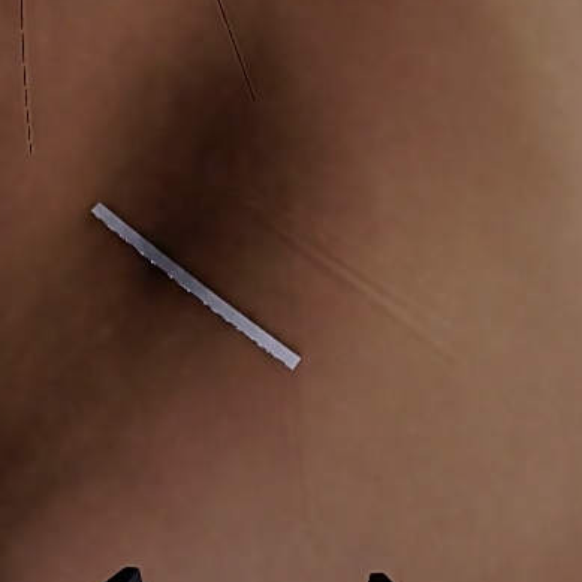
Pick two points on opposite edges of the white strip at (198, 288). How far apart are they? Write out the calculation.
Real span ≈ 12.1 cm
Opposite edges: (94, 208), (296, 364)
Span in pixels = √((296 − 94)² + (364 − 208)²) = 255 px
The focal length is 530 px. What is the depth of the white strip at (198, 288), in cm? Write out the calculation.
Depth = focal length × real span / span in pixels = 530 × 12.1 / 255 = 25.1 cm
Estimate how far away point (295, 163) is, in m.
0.27
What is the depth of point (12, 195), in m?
0.24
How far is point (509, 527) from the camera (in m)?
0.21
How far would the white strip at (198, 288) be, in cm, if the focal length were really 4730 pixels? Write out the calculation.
Depth = focal length × real span / span in pixels = 4730 × 12.1 / 255 = 224.4 cm
